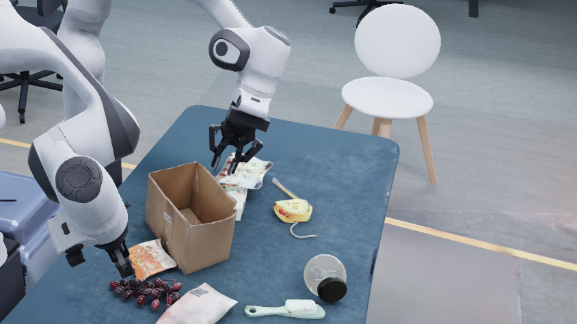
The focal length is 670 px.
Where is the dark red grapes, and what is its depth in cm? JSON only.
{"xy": [148, 288], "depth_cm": 146.0}
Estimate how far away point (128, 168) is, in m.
3.310
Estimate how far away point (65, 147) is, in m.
1.031
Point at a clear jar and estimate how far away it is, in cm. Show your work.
Position in the image: (327, 268)
Opposite edges: (304, 281), (342, 263)
Size in pixels = sqrt((342 - 304)^2 + (281 - 263)^2) = 42 px
Physical size ≈ 9.2 cm
Distance from the camera = focal length * physical size / size in pixels = 670 * 9.2 / 42 = 146.8 cm
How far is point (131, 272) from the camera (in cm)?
120.2
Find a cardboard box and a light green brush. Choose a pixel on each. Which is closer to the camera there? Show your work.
Cardboard box: at (189, 188), depth ≈ 172.5 cm
Light green brush: at (316, 310), depth ≈ 144.0 cm
Compare the depths: 144.0 < 172.5
Closer: light green brush
